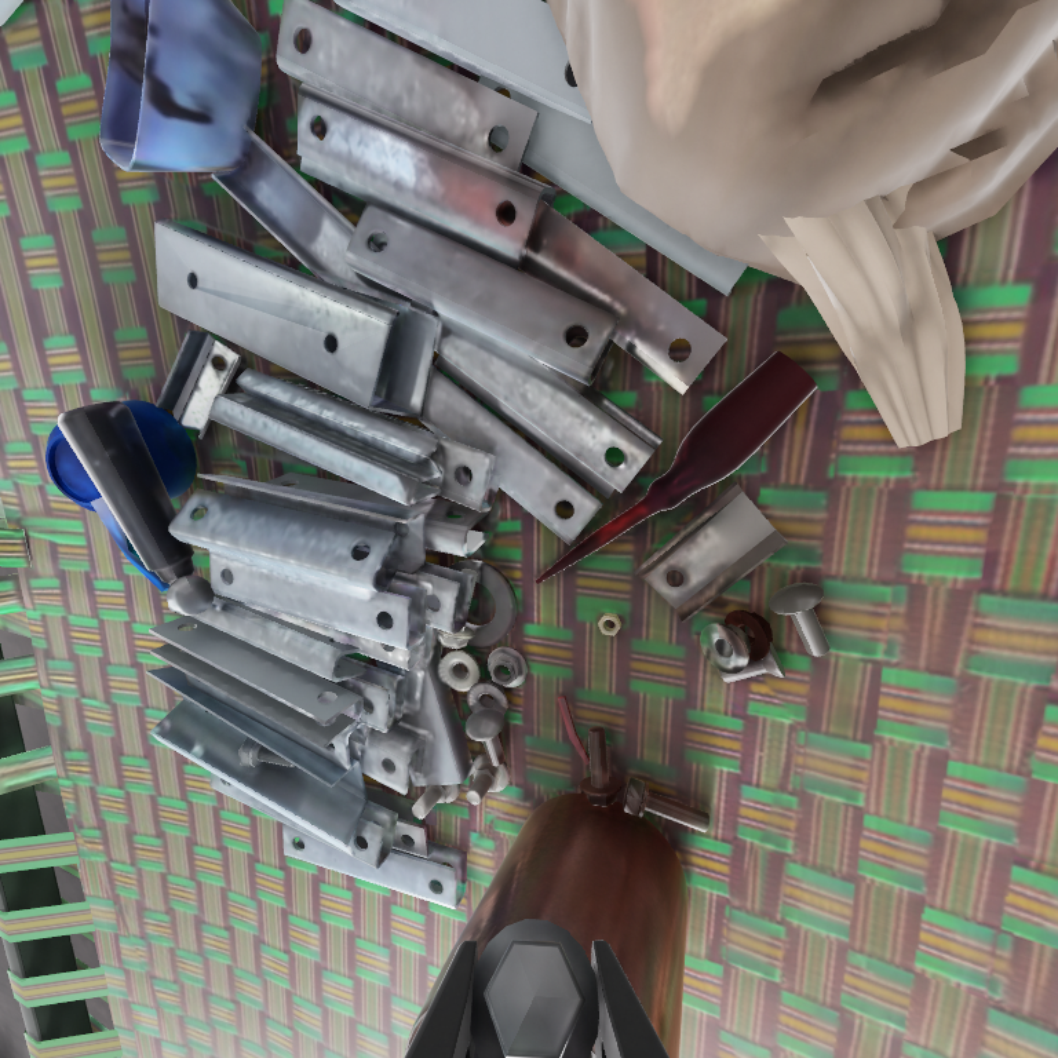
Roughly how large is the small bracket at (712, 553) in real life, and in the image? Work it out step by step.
Physical span ≈ 6.6 cm
Edge pixels: (663, 597), (760, 512)
Apparent span = sqrt((760 - 663)^2 + (597 - 512)^2) = 129 px
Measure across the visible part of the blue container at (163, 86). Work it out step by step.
Physical span ≈ 8.8 cm
Edge pixels: (106, 86), (260, 86)
Apparent span = 260 - 106 = 154 px
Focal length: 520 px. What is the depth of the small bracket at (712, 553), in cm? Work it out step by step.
Distance from the camera = focal length * physical span / apparent span = 520 * 6.6 / 129 = 26.6 cm
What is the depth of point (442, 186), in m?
0.250
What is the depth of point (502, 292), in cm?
24.8
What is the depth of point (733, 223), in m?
0.157
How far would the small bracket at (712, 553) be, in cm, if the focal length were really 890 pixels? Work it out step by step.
Distance from the camera = focal length * physical span / apparent span = 890 * 6.6 / 129 = 45.5 cm
